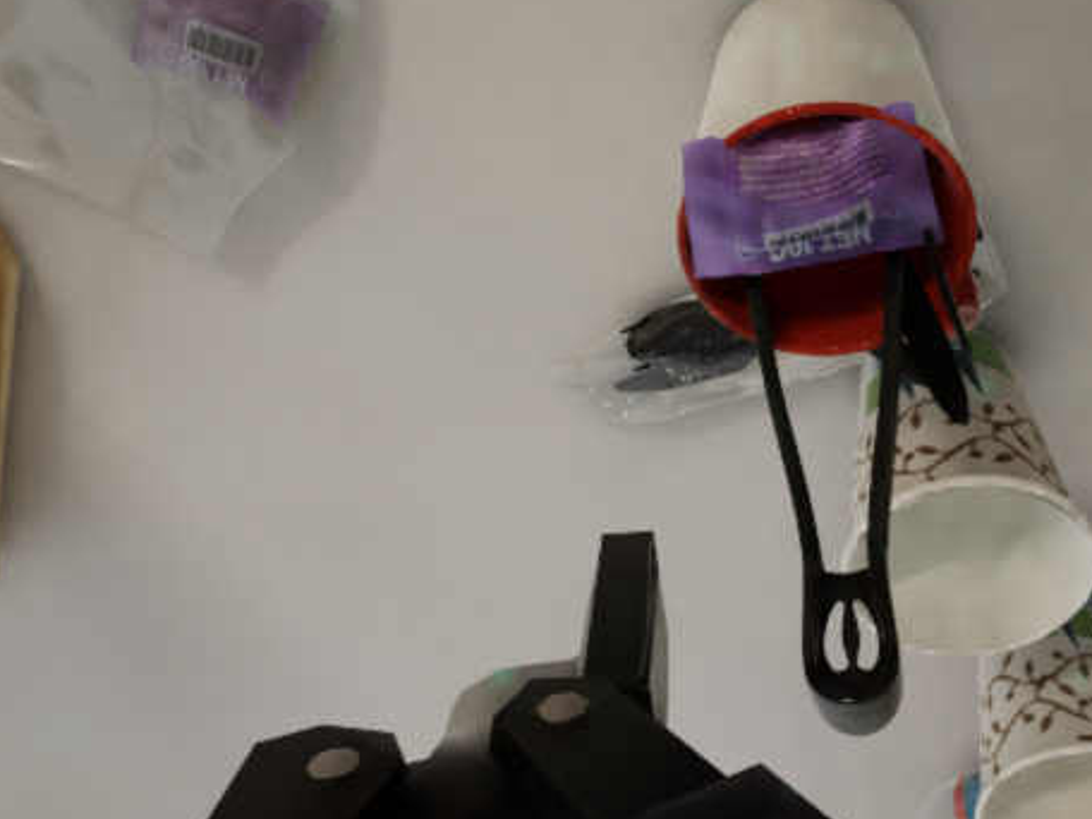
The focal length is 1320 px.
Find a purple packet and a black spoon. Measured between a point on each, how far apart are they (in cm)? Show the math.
Purple packet: pixel (824, 216), depth: about 36.7 cm
Black spoon: pixel (939, 358), depth: about 38.3 cm
Gap in the image plane: about 5.4 cm
Depth gap = 38.3 - 36.7 = 1.6 cm
Straight-line distance = sqrt(gap in the image plane^2 + depth gap^2) = sqrt(5.4^2 + 1.6^2) = 5.6 cm
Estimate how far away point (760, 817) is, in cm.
8.9
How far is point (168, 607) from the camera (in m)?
0.650
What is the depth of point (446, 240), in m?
0.524
